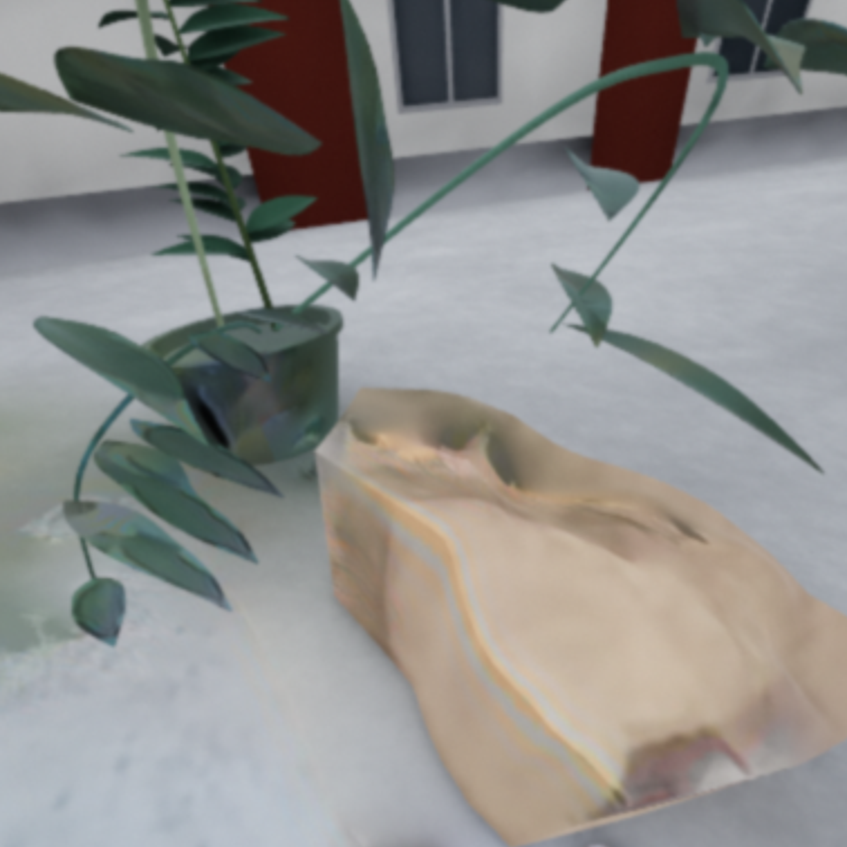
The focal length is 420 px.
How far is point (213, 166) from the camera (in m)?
0.650
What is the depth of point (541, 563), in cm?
24.2
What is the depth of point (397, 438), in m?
0.338
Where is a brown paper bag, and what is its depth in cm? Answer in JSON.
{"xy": [695, 664], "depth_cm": 19.9}
